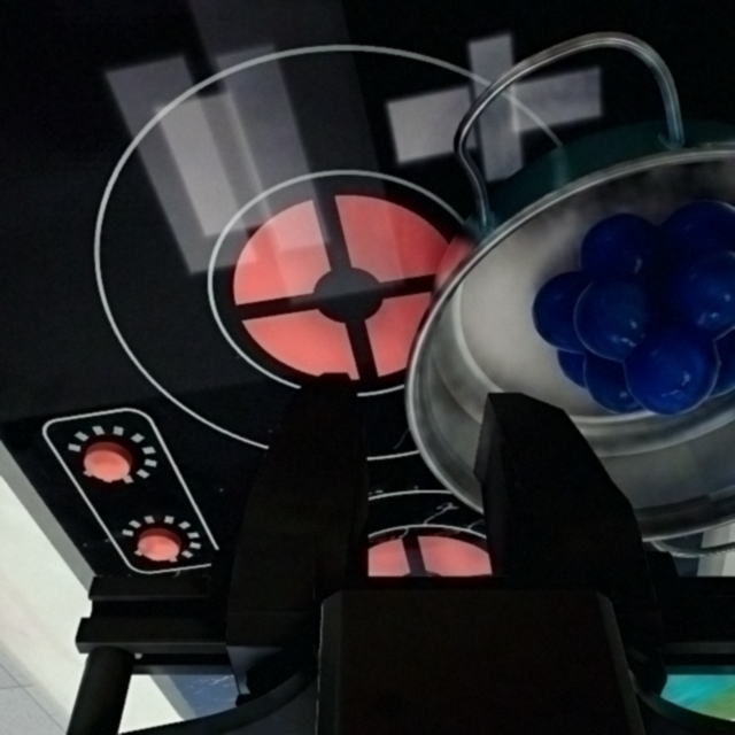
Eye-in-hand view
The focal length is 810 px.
Is it the case that point [627, 528] is closer to the camera than the blue grapes located at [645, 347]?
A) No
B) Yes
Answer: B
Is the distance from the camera to point [647, 509] smaller than the distance from the camera to point [718, 218]?
A) No
B) Yes
Answer: A
how far is it point [647, 509] to the blue grapes located at [645, 347]
A) 2.2 inches
B) 1.1 inches
Answer: A
Could you estimate how far point [438, 581] is from the camera?
A) 4.6 inches
B) 7.5 inches
Answer: A
I'd like the distance from the camera to point [185, 77].
A) 5.8 inches
B) 3.0 inches
Answer: A
Find the depth of point [35, 332].
A) 4.7 inches
B) 7.3 inches
Answer: B
Along the viewing direction, how far away is point [250, 89]?
A) 10.8 inches
B) 20.1 inches
C) 5.8 inches
Answer: C
